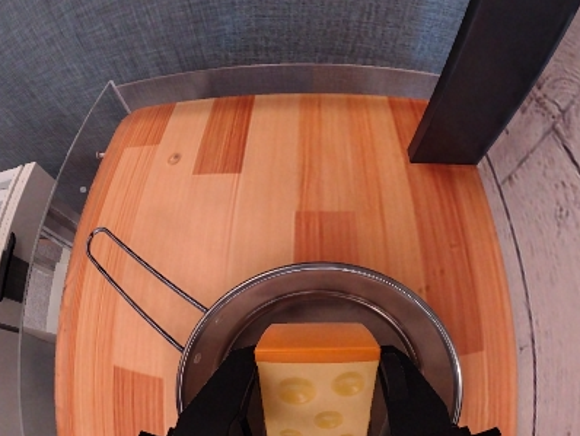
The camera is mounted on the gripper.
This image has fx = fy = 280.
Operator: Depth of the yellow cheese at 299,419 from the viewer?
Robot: 8.0 centimeters.
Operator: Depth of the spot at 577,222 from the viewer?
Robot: 6.4 centimeters.
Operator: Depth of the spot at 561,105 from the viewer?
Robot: 6.5 centimeters.
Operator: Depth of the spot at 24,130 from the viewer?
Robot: 27.0 centimeters.
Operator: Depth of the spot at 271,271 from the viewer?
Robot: 9.5 centimeters.
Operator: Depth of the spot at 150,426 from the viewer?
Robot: 9.4 centimeters.
